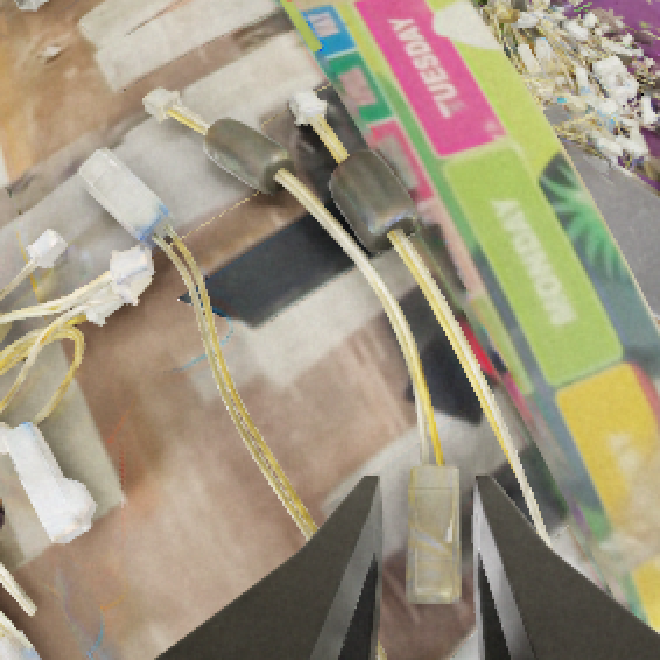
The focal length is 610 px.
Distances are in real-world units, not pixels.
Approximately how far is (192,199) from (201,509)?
2.79 inches

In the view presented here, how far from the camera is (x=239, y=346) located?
0.13m

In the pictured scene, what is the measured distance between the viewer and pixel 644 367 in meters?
0.15

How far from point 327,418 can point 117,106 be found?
3.94 inches

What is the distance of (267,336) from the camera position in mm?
133

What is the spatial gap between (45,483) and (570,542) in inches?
4.52

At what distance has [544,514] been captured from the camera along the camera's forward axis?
0.12 metres

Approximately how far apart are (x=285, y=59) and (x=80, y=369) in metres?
0.09

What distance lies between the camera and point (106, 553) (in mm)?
127

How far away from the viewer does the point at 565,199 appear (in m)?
0.17

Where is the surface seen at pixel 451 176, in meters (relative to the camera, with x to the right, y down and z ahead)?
(0.033, -0.044, 0.168)

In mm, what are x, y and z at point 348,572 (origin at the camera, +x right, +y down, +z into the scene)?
(2, 31, 74)

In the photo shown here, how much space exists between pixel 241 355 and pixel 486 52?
127mm

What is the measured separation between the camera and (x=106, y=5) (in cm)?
16.0

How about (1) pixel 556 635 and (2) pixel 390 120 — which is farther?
(2) pixel 390 120

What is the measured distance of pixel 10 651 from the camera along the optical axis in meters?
0.12

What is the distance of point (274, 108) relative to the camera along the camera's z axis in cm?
14.5

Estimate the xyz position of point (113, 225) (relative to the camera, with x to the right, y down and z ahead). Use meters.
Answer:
(-0.053, -0.026, 0.142)
